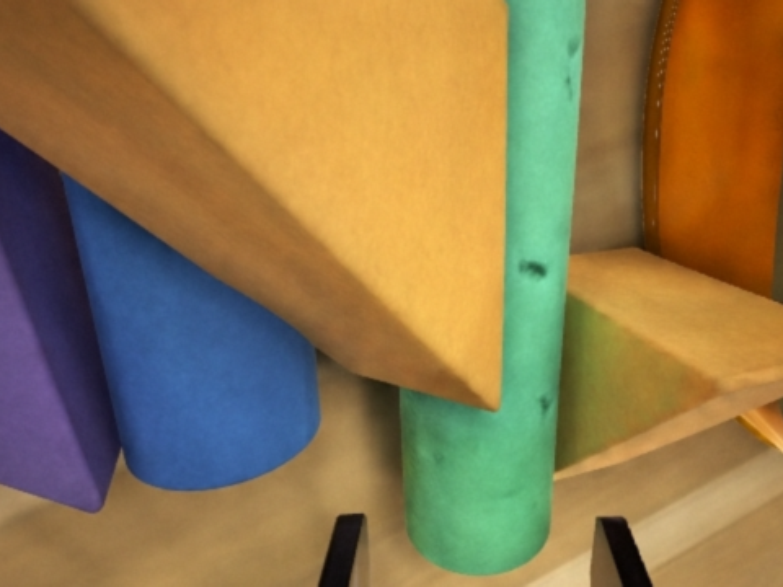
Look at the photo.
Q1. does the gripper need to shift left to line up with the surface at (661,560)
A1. no

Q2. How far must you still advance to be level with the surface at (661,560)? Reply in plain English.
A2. To be level with the surface at (661,560), the gripper must still advance 5.8 cm.

